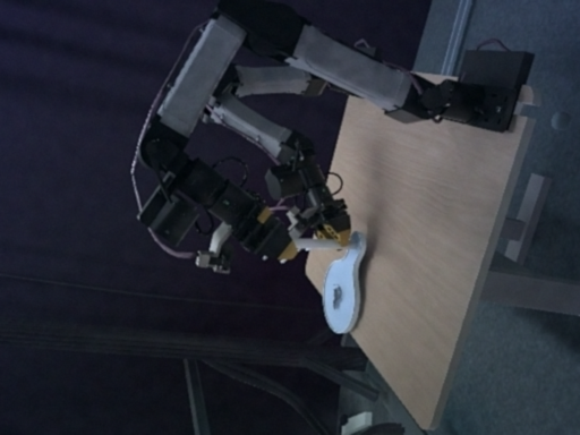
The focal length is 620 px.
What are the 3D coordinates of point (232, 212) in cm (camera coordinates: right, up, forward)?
(-8.5, 0.8, 91.5)

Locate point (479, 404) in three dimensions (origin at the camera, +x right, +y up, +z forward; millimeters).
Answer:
(585, -578, 1901)

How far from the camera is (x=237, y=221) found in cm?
92.3

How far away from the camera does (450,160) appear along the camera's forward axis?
44.36 inches

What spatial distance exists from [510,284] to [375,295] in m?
0.304

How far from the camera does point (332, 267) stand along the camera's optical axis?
4.887ft

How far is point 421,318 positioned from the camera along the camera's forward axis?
1.129 metres

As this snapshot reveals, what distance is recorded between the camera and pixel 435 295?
1099 millimetres

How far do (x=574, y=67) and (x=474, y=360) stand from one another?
0.934 metres

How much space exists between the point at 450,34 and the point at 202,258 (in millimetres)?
1902

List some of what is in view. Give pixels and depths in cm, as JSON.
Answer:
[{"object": "light blue stand", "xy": [348, 309], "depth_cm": 140.2}]

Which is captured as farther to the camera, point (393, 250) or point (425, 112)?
point (393, 250)

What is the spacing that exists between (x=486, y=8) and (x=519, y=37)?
0.924 feet

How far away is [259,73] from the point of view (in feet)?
4.891

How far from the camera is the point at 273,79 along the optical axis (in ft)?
4.909

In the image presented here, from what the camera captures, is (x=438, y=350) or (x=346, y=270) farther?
(x=346, y=270)

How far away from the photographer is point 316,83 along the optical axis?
5.089 feet

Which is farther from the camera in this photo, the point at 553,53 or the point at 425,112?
the point at 553,53
